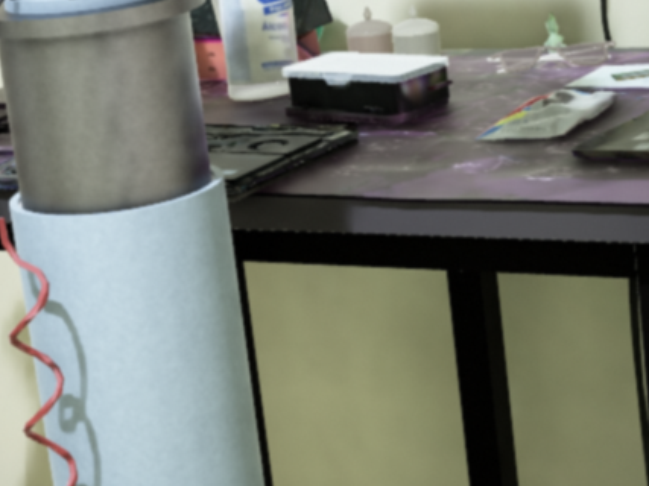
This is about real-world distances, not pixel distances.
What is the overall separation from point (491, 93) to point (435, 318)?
0.49 meters

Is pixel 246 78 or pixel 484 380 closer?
pixel 246 78

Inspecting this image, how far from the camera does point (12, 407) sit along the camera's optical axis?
10.379 ft

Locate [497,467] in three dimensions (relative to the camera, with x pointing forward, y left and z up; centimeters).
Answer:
(263.0, -20.3, -26.3)

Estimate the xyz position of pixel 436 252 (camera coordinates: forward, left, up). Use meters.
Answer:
(2.035, -0.102, -0.009)

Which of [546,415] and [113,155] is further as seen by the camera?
[546,415]

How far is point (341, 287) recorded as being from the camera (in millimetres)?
2808

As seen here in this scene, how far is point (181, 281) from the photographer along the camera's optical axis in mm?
1771

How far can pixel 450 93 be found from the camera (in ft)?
7.71

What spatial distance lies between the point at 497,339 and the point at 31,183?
3.139 ft

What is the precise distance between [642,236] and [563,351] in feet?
2.72

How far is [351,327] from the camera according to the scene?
2.82 metres

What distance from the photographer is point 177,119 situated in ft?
5.78

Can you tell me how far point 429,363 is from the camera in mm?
2772

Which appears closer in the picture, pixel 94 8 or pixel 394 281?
pixel 94 8

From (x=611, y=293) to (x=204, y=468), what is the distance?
3.009 ft

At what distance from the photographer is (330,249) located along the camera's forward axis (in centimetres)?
209.2
